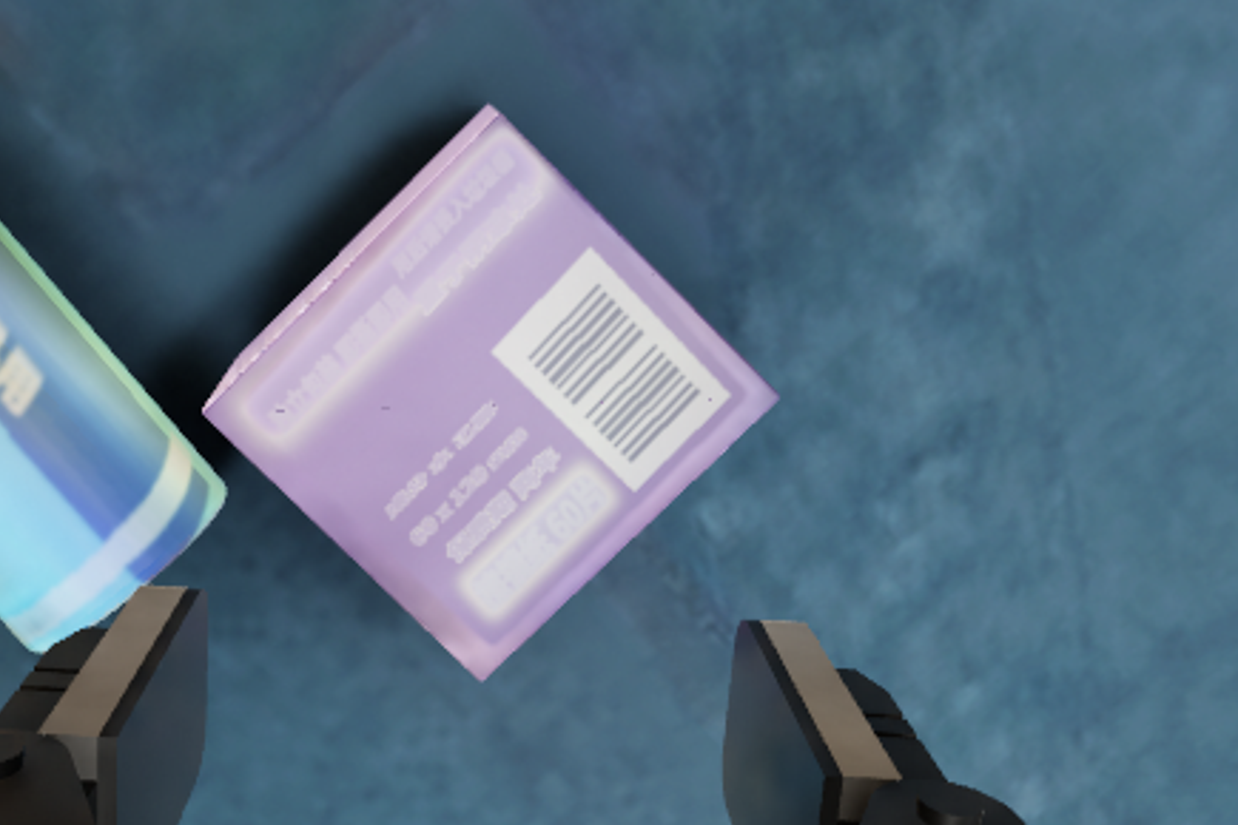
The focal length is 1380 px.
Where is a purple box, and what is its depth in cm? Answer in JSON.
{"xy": [471, 402], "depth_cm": 22.8}
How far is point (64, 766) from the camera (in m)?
0.107
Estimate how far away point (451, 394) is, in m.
0.227
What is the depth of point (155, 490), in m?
0.237
